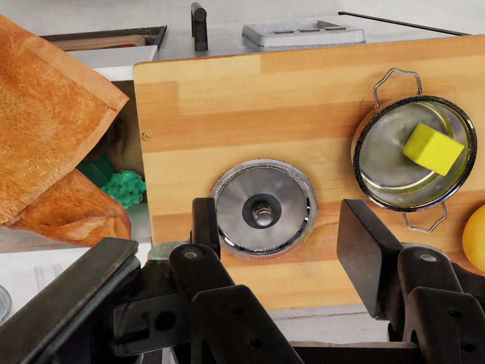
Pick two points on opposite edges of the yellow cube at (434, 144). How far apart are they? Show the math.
True size ≈ 3.0 cm
Edges: (422, 166), (442, 133)
Size in the image = √((442 − 422)² + (166 − 133)²) = 39 px
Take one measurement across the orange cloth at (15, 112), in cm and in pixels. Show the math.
True size ≈ 18.0 cm
Edges: (15, 23), (15, 230)
Size in the image = 230 − 23 = 207 px
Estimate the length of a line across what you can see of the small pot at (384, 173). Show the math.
True size ≈ 10.0 cm
Edges: (372, 202), (448, 100)
Size in the image = √((448 − 372)² + (202 − 100)²) = 127 px
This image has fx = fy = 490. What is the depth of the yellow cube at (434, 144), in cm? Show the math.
Depth = focal length × true size / size in the image = 490 × 3.0 / 39 = 37.7 cm
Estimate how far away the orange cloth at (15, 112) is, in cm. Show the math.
Depth = focal length × true size / size in the image = 490 × 18.0 / 207 = 42.6 cm
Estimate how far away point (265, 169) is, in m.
0.427
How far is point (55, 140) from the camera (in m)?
0.410
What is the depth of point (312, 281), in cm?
46.6
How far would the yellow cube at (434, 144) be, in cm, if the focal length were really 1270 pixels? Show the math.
Depth = focal length × true size / size in the image = 1270 × 3.0 / 39 = 97.7 cm
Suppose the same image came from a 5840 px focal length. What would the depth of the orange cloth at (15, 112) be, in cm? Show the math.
Depth = focal length × true size / size in the image = 5840 × 18.0 / 207 = 507.8 cm
